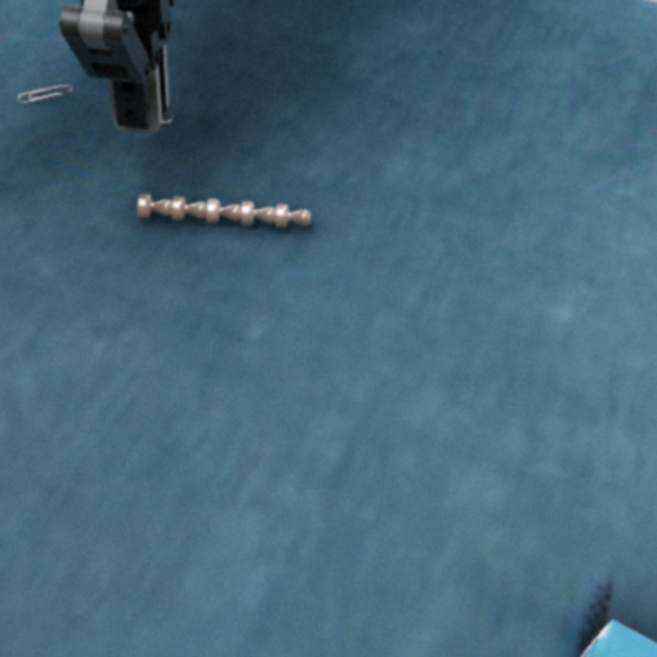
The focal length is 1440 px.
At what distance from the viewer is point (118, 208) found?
679mm

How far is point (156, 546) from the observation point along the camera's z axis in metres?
0.55

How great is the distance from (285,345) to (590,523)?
0.15 meters

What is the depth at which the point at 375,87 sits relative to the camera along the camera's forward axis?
75.4 cm

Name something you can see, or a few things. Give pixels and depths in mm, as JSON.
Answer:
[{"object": "beaded rod", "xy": [237, 214], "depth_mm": 667}]

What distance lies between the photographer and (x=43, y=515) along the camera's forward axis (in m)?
0.55

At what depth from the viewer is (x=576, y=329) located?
24.95 inches

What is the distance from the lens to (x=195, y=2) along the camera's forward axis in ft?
2.64

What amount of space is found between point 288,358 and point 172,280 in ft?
0.23

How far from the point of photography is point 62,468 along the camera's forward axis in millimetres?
570

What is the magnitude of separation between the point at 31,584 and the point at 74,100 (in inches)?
11.54

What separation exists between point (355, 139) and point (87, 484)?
0.25 metres

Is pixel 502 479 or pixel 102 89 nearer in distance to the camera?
pixel 502 479

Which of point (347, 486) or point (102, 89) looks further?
point (102, 89)

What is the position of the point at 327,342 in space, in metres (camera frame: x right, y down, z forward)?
(0.000, 0.006, 0.623)

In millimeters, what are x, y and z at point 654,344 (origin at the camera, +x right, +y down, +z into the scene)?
(144, 7, 629)

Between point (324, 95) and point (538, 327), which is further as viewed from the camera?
point (324, 95)

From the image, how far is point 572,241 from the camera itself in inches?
26.57
